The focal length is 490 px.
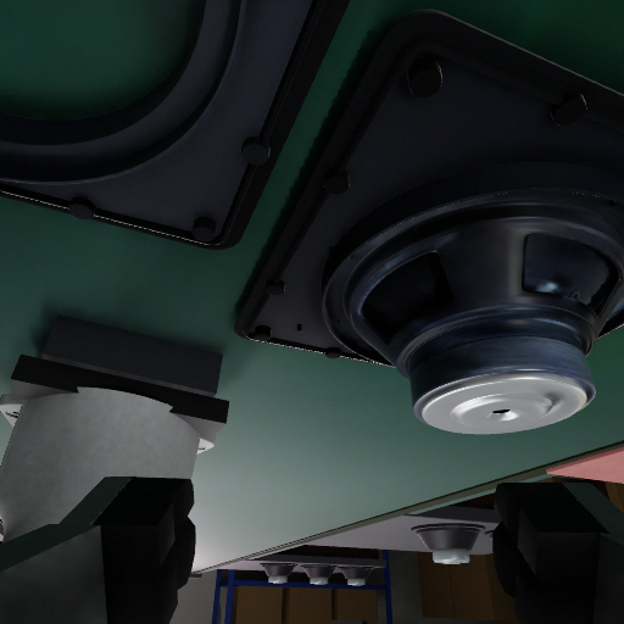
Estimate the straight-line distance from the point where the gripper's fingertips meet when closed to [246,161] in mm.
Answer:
185

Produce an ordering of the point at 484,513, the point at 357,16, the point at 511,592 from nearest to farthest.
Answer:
the point at 511,592 < the point at 357,16 < the point at 484,513

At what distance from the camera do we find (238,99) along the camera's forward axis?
0.691 feet

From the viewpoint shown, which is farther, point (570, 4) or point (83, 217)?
point (83, 217)

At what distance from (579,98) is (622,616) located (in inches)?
7.99

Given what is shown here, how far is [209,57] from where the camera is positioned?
0.19 m

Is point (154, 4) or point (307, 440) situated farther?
point (307, 440)

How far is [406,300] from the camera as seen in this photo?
289 millimetres

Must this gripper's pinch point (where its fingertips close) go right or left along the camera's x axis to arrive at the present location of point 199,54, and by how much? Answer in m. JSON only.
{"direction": "left", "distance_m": 0.049}

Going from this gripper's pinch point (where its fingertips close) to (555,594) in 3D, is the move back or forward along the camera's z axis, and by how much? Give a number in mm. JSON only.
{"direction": "back", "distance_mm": 20}

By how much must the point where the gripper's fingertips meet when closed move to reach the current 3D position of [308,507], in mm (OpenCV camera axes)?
(-13, 423, 1054)

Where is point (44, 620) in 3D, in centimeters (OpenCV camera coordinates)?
(-3.5, 4.0, 6.3)

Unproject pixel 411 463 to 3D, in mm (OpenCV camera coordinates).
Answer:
(160, 245, 785)

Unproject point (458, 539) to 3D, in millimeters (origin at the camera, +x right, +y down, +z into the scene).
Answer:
(389, 603, 1290)

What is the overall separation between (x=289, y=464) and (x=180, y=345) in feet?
1.45

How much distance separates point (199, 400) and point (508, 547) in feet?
1.22

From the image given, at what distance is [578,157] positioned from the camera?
0.23m

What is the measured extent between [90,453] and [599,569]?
0.37 m

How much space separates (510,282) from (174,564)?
0.723 feet

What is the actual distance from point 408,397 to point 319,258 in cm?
28.8

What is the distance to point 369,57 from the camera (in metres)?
0.21

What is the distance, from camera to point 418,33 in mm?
186

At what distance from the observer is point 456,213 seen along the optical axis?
253mm

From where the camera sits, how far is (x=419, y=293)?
0.921ft

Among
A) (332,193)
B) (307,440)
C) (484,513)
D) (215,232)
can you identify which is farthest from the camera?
(484,513)

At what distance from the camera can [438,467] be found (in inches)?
31.62

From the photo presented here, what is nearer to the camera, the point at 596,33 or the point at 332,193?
the point at 596,33
